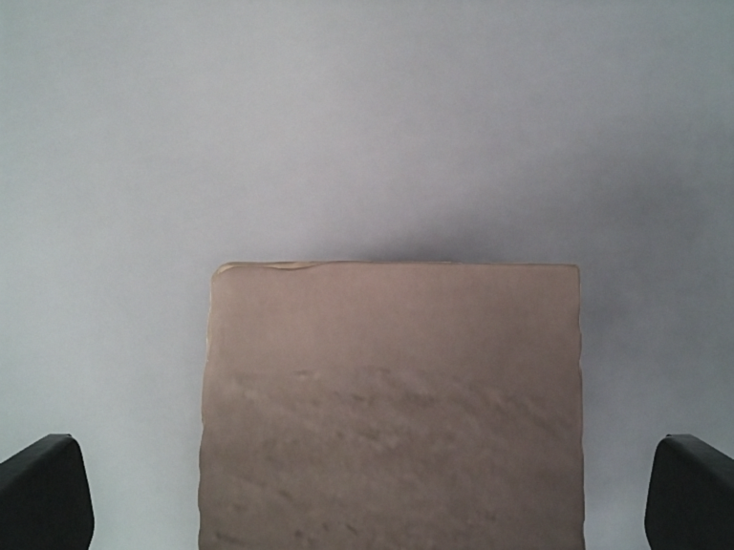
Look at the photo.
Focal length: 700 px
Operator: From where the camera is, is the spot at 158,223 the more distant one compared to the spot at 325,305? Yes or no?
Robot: Yes.
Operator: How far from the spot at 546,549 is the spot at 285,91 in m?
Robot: roughly 0.121 m
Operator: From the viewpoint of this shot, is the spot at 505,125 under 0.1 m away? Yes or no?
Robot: No.
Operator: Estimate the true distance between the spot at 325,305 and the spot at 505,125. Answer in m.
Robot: Roughly 0.087 m.
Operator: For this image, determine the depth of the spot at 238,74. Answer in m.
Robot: It's 0.175 m away.
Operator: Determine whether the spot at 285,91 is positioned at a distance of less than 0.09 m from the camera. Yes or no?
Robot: No.
